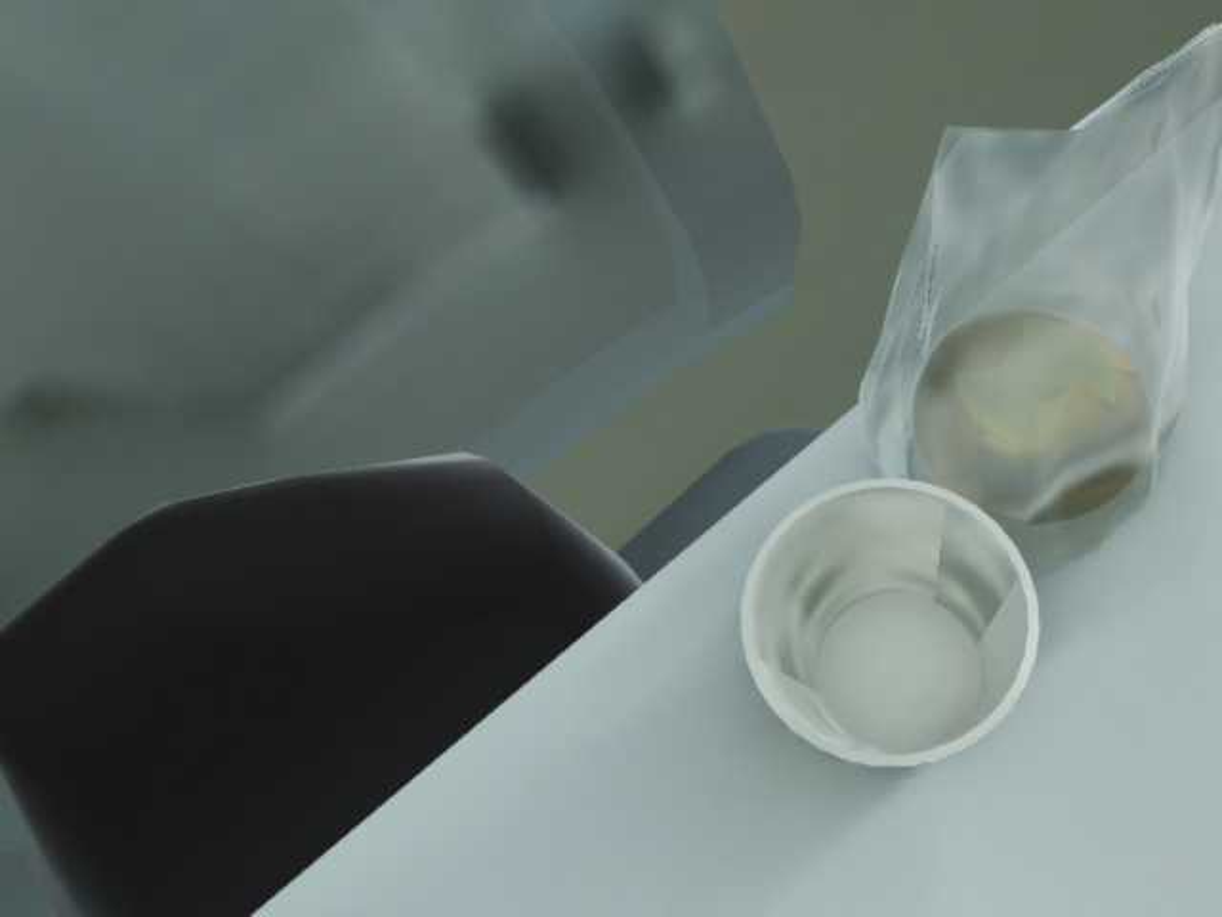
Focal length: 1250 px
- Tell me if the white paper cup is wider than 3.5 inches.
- nope
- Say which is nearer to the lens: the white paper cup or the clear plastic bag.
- the clear plastic bag
